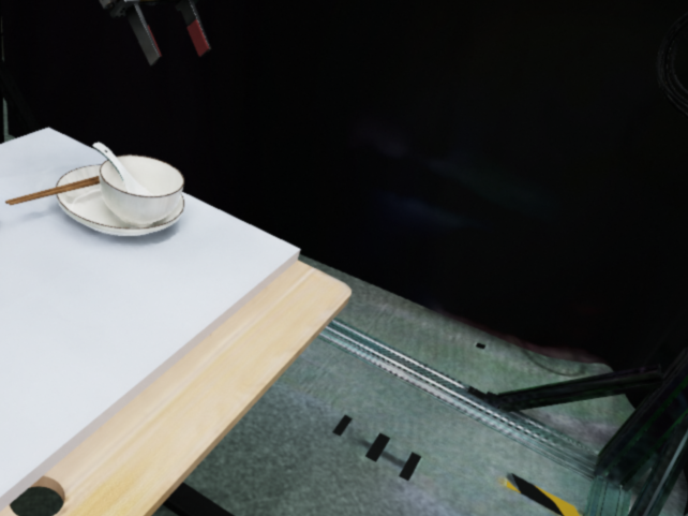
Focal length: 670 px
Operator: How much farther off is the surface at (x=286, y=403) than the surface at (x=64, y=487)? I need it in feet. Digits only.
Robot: 3.4
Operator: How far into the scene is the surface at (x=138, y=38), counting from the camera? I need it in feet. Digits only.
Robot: 2.9
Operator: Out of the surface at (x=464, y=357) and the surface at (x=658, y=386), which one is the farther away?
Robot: surface at (x=464, y=357)
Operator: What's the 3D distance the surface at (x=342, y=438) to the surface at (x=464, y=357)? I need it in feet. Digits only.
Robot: 1.8
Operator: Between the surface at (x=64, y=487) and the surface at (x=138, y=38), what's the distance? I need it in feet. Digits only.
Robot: 2.0
